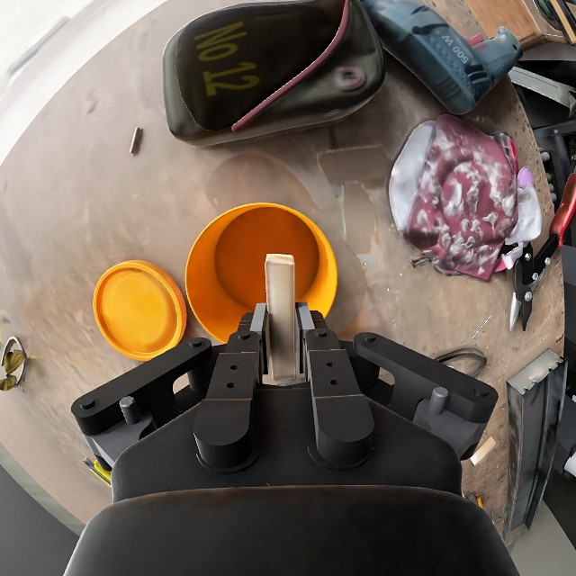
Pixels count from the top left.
Operator: Work out how far the maroon floral cloth at (460, 183) is from the camera's viewpoint. [meters]
Robot: 0.246
Operator: Tell me if the red handled tin snips at (531, 271) is farther away than the wooden block at (280, 355). Yes or no?
Robot: yes
Operator: Estimate how far from the lens the orange plastic tub lid at (146, 321) is. [meters]
Robot: 0.304
Operator: What is the distance between the wooden block at (280, 355) and the maroon floral cloth at (460, 183), measured point to point? [meters]
Robot: 0.246
Operator: depth of the dark olive bag at (328, 66)
[meters]
Robot: 0.186
